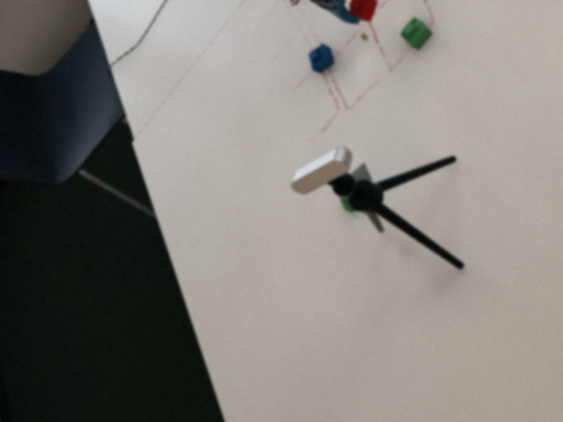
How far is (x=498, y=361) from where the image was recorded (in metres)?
0.920

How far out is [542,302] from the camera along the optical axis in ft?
2.932

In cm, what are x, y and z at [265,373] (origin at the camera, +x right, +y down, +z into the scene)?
(-2.5, 25.3, 120.1)

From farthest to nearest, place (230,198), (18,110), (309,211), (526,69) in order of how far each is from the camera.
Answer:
1. (18,110)
2. (230,198)
3. (309,211)
4. (526,69)

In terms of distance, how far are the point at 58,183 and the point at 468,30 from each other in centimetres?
158.7

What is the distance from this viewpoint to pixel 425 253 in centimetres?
102.7

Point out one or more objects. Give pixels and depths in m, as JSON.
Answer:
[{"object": "green block", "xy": [419, 28], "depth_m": 1.083}]

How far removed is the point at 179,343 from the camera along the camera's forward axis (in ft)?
8.471

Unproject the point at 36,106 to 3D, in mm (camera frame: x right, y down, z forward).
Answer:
(-792, -339, 2527)

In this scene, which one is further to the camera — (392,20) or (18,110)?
(18,110)

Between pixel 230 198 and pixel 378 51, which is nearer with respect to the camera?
pixel 378 51

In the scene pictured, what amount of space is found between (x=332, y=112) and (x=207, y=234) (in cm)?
33.2

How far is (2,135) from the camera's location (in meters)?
2.404

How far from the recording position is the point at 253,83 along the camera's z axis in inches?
53.62

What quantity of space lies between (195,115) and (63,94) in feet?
3.929

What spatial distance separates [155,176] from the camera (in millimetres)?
1525

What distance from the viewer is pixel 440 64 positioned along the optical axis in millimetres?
1071

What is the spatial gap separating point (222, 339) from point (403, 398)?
0.383m
